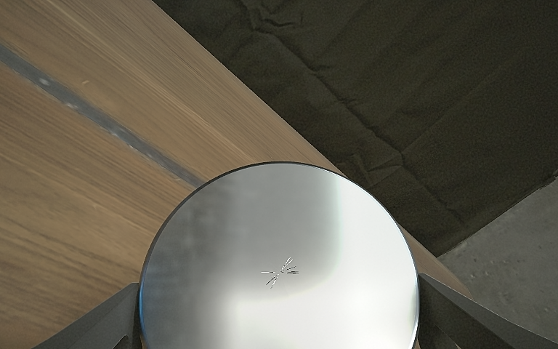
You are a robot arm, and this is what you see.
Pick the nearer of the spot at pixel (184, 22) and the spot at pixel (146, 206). the spot at pixel (146, 206)
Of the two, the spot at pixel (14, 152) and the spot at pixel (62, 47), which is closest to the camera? the spot at pixel (14, 152)
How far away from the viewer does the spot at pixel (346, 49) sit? 63.5 cm
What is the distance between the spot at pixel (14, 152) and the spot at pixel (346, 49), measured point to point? 54.3 cm
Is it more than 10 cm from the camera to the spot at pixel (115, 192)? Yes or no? yes
